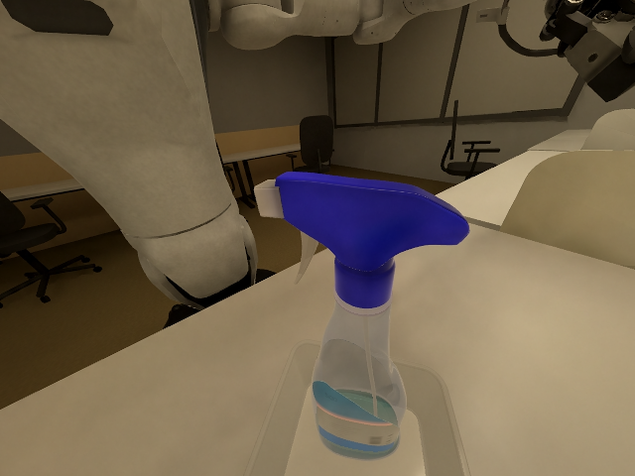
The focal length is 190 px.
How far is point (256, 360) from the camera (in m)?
0.287
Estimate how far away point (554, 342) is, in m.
0.272
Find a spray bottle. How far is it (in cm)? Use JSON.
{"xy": [364, 369], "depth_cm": 12.3}
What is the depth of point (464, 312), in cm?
32.4
